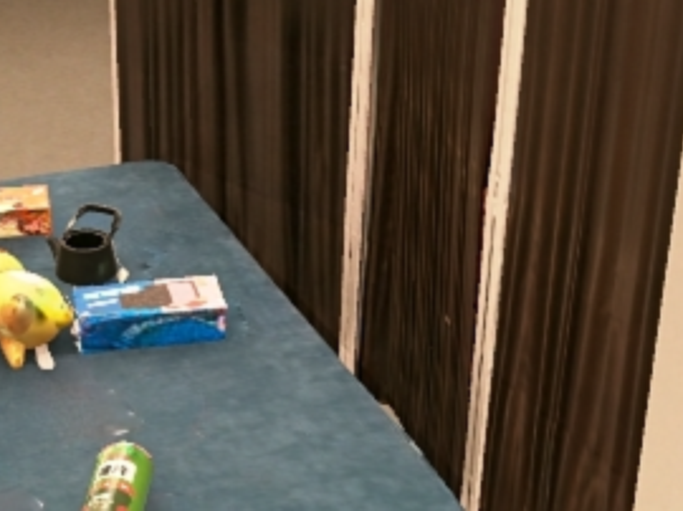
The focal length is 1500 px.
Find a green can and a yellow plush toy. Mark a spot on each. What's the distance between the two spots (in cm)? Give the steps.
Green can: pixel (122, 492), depth ≈ 169.5 cm
Yellow plush toy: pixel (18, 304), depth ≈ 201.6 cm
Offset in the image plane ≈ 24.3 cm
Depth offset = 201.6 − 169.5 = 32.1 cm
Straight-line distance = √(offset in the image plane² + depth offset²) = √(24.3² + 32.1²) = 40.3 cm
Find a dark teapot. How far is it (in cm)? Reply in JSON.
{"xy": [94, 254], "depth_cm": 225.7}
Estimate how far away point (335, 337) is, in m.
2.889
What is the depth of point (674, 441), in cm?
71.2
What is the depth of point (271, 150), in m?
2.721
